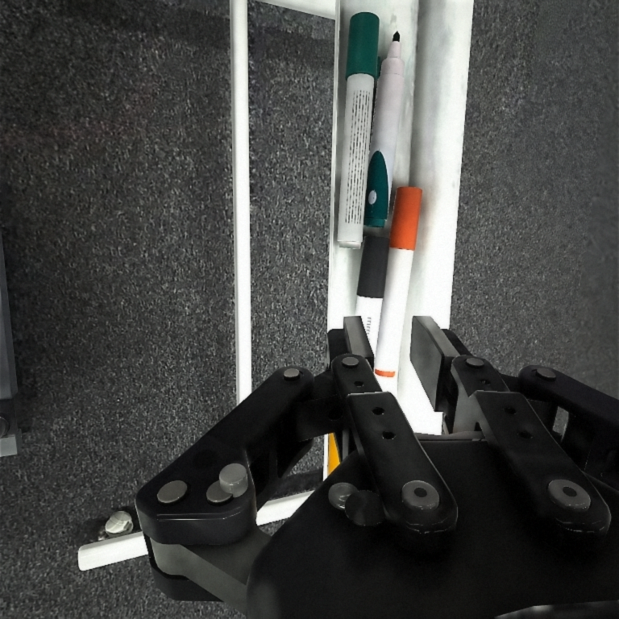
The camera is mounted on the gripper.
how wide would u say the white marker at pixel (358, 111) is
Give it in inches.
Side to side, the width of the white marker at pixel (358, 111) is about 0.7 inches.
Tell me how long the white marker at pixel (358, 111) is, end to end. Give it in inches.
At full length, the white marker at pixel (358, 111) measures close to 4.2 inches.
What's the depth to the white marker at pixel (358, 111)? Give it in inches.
The image puts the white marker at pixel (358, 111) at a depth of 9.7 inches.
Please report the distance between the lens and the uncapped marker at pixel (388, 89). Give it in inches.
Seen from the camera, the uncapped marker at pixel (388, 89) lies at a depth of 9.9 inches.
